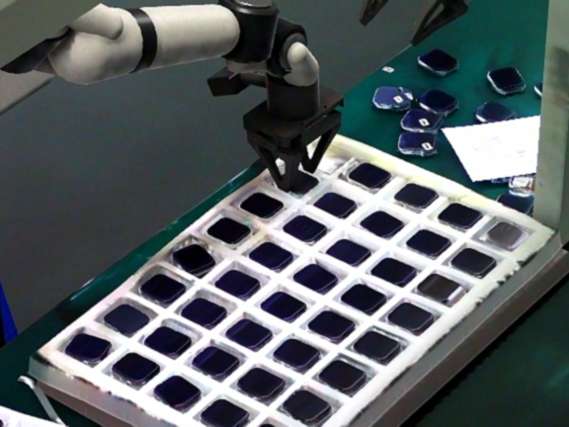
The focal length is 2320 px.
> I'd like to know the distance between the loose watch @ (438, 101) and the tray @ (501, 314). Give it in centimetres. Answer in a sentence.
In the real scene, the loose watch @ (438, 101) and the tray @ (501, 314) are separated by 41 cm, point to point.
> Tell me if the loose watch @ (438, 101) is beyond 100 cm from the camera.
Yes.
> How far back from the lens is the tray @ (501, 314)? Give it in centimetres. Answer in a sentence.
Along the camera's viewing axis, the tray @ (501, 314) is 244 cm out.
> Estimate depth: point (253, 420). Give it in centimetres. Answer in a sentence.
Seen from the camera, point (253, 420) lies at a depth of 228 cm.
